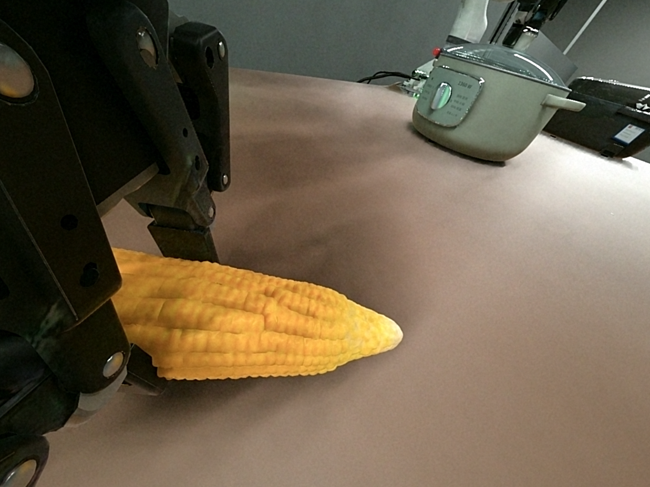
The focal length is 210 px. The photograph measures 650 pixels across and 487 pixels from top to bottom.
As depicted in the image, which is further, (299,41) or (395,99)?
(299,41)

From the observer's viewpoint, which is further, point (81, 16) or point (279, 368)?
point (279, 368)

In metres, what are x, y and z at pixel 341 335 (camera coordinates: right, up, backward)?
(0.007, -0.038, -0.085)

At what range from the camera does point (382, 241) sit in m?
0.197

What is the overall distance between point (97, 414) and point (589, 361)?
294mm

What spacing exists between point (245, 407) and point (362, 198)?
21.1 centimetres

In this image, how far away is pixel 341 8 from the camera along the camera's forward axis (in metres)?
1.119

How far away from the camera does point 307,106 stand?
1.528ft

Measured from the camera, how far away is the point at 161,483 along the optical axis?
76mm

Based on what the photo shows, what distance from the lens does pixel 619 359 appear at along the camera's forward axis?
15.5 centimetres

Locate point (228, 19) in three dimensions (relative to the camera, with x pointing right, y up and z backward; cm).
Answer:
(-40.7, 94.4, -89.6)

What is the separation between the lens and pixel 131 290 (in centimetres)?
7.2

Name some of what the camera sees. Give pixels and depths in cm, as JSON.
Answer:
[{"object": "green pot", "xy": [522, 105], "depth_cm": 34.4}, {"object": "yellow corn", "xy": [196, 329], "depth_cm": 7.2}]

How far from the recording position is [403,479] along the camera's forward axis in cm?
8.9

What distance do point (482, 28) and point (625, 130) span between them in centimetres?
60.7

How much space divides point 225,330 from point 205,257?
0.140 feet

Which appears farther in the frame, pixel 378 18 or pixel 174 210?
pixel 378 18

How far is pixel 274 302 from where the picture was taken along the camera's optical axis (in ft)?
0.270
